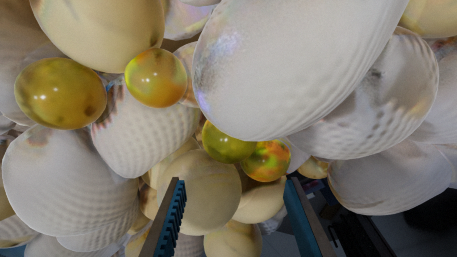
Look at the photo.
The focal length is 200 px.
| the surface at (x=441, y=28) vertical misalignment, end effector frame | up: 8.6 centimetres |
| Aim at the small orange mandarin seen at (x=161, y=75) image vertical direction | up |
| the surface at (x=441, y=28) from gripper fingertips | 16.0 centimetres |
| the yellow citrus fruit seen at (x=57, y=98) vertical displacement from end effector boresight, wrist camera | up: 4.7 centimetres |
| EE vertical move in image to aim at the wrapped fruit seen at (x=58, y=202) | down |
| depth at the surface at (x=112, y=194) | 18.6 centimetres |
